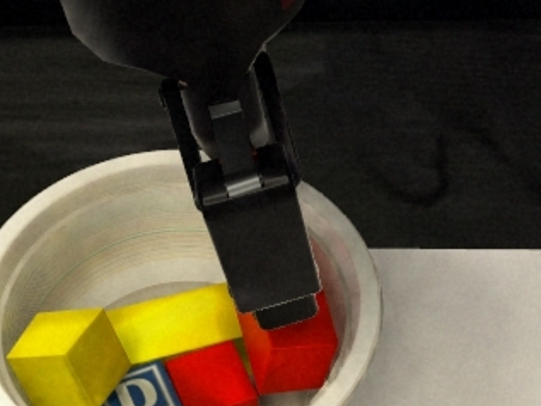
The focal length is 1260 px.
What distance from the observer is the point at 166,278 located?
1.807 ft

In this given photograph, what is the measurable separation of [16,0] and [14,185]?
0.32 metres

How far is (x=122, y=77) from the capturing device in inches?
70.52

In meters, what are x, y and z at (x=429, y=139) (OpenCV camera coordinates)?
(0.214, -0.087, 1.702)

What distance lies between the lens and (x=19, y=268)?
50.0 cm

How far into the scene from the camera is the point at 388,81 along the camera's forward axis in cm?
177.9

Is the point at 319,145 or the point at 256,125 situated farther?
the point at 319,145

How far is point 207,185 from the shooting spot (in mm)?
350

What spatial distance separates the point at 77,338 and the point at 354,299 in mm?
105

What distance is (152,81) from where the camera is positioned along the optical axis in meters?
1.79

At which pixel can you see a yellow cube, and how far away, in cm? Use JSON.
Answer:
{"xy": [50, 369], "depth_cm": 46.6}

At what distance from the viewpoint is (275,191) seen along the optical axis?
34.7 centimetres

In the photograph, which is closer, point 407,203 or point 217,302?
point 217,302

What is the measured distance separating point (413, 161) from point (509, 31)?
306 mm

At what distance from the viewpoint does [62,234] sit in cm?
51.6

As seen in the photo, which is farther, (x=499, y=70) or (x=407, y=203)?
(x=499, y=70)

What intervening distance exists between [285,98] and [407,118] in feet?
0.56

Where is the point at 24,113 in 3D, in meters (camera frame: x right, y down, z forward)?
(-0.334, -0.122, 1.746)
